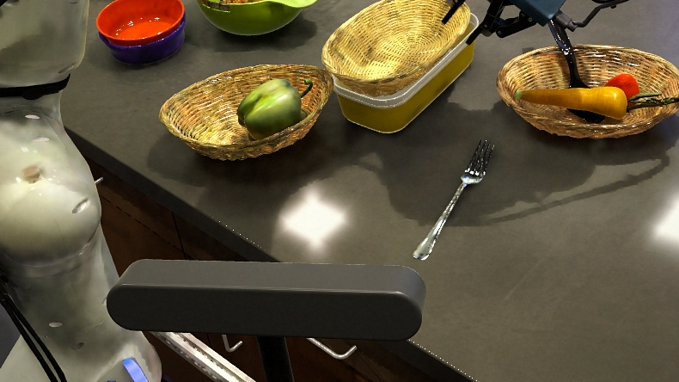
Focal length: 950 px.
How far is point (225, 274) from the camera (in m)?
0.519
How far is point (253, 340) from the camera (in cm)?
134.7
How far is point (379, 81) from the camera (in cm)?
118.7
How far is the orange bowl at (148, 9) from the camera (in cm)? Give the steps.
Real size ≈ 13.8 cm
Edges: (97, 29), (183, 8)
Size in the image = √((183 - 97)² + (29 - 8)²) = 89 px
Depth = focal length × real size / size in the image = 950 × 13.8 / 89 = 147.3 cm
